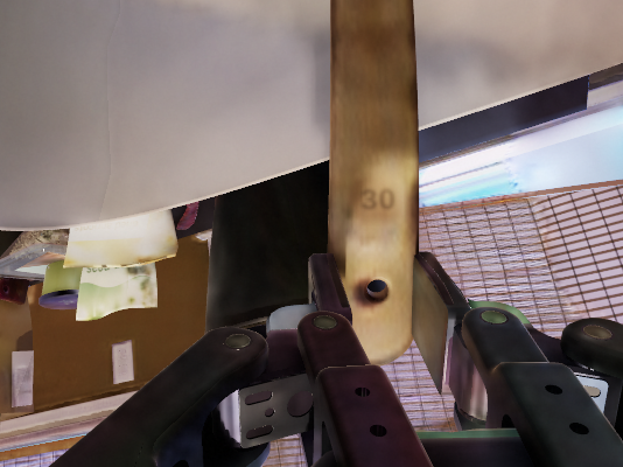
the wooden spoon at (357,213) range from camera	0.164 m.
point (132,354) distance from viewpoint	1.772 m.
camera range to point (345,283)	0.168 m.
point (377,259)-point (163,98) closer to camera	Point (377,259).
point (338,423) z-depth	0.091 m.
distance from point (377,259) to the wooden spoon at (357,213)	0.014 m.
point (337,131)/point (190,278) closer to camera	Point (337,131).
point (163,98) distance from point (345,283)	0.104 m.
